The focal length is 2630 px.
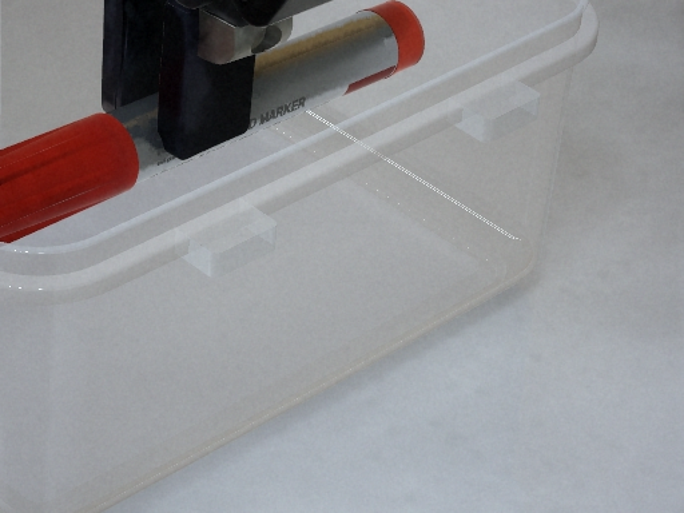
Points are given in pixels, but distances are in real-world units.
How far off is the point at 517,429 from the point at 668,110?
0.15 meters

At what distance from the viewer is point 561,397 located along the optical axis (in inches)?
23.57

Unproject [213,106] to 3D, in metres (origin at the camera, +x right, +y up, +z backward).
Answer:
(-0.027, 0.032, -0.561)

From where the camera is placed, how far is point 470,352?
61.0 cm

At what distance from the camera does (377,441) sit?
58.1 cm

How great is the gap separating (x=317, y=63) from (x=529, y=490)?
107 mm

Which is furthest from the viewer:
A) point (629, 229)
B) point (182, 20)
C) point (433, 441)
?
point (629, 229)

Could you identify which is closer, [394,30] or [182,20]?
[182,20]

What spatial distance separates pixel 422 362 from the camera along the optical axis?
60.5 centimetres

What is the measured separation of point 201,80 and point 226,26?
20 millimetres

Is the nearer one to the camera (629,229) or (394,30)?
(394,30)

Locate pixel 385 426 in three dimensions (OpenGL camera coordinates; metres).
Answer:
(0.010, -0.038, -0.585)

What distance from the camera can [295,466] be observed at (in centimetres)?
57.1

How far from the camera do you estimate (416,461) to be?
0.58 metres

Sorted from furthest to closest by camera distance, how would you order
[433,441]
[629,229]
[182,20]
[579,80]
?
[579,80] > [629,229] > [433,441] > [182,20]

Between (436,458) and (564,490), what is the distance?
29 mm

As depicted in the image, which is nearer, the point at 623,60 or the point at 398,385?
the point at 398,385

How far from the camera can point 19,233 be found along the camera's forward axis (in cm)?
54.5

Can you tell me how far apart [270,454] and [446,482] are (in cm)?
3.9

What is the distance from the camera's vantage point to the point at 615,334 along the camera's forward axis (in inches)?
24.40

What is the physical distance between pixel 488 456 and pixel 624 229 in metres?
0.10

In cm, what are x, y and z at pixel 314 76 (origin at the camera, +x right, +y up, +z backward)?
(-0.6, 4.0, -59.2)

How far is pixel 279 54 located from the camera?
590mm
